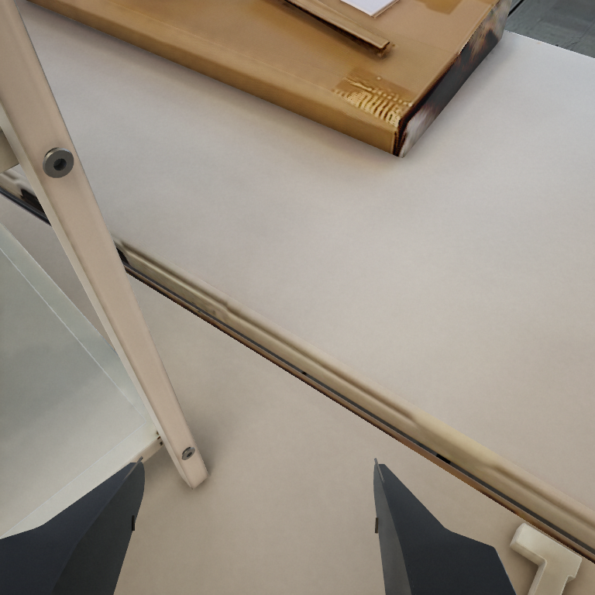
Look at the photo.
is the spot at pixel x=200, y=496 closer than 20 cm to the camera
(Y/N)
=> N
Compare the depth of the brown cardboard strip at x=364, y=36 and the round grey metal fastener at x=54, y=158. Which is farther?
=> the brown cardboard strip
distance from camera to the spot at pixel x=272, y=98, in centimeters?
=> 73.8 cm
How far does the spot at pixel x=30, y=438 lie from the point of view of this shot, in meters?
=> 0.406 m
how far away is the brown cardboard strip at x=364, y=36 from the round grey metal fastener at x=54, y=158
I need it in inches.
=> 23.1 in
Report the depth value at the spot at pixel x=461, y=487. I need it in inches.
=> 17.7 in
